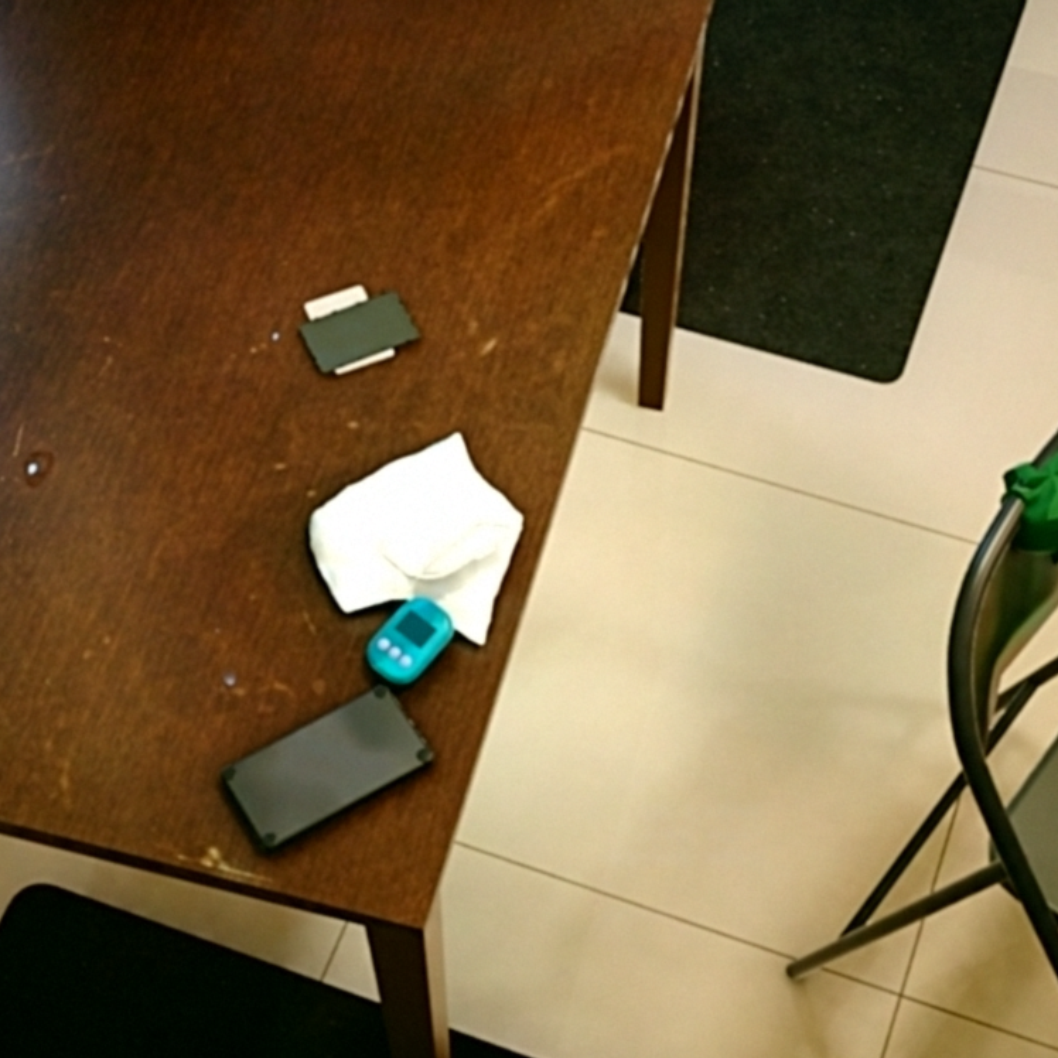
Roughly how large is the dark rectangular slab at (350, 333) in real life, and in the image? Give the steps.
Physical size ≈ 9.6 cm
Edge pixels: (309, 349), (407, 313)
Apparent size = sqrt((407 - 309)^2 + (349 - 313)^2) = 104 px
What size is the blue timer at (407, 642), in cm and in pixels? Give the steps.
Physical size ≈ 7.4 cm
Edge pixels: (380, 674), (439, 606)
Apparent size = sqrt((439 - 380)^2 + (674 - 606)^2) = 90 px
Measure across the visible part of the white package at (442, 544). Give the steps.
Physical size ≈ 16.2 cm
Edge pixels: (355, 609), (504, 499)
Apparent size = sqrt((504 - 355)^2 + (609 - 499)^2) = 185 px
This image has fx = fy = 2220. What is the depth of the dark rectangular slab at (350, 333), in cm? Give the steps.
Distance = focal length * physical size / apparent size = 2220 * 9.6 / 104 = 204.9 cm
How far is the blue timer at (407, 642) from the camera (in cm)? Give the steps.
Distance = focal length * physical size / apparent size = 2220 * 7.4 / 90 = 182.5 cm
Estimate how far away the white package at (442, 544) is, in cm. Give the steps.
Distance = focal length * physical size / apparent size = 2220 * 16.2 / 185 = 194.4 cm
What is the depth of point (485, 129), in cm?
215.4
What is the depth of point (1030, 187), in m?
3.05
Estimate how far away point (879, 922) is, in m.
2.21
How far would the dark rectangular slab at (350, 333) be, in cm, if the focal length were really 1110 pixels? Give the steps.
Distance = focal length * physical size / apparent size = 1110 * 9.6 / 104 = 102.5 cm
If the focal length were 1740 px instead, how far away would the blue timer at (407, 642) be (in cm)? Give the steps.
Distance = focal length * physical size / apparent size = 1740 * 7.4 / 90 = 143.1 cm
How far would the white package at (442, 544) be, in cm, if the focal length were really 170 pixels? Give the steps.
Distance = focal length * physical size / apparent size = 170 * 16.2 / 185 = 14.9 cm
